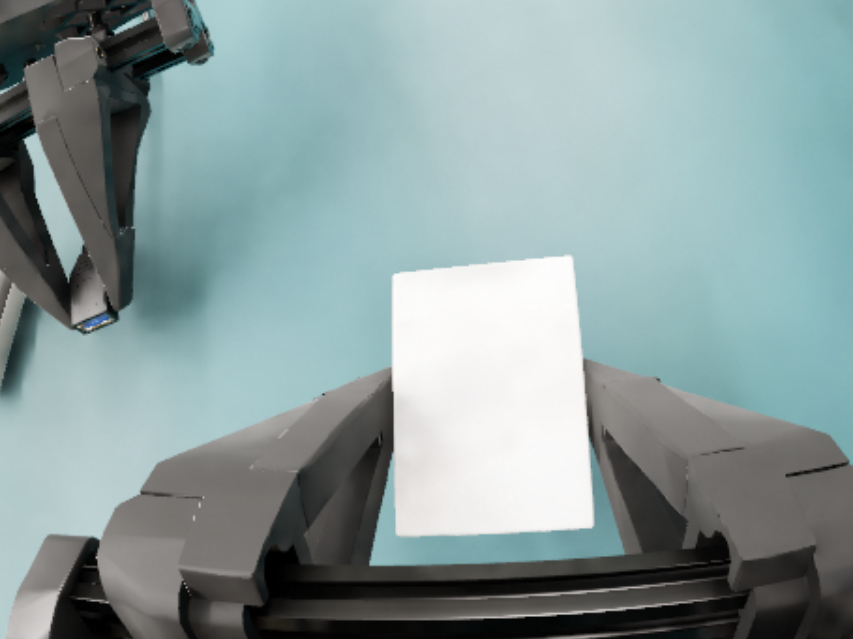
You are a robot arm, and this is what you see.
The white carton width in inches? Just the number. 2
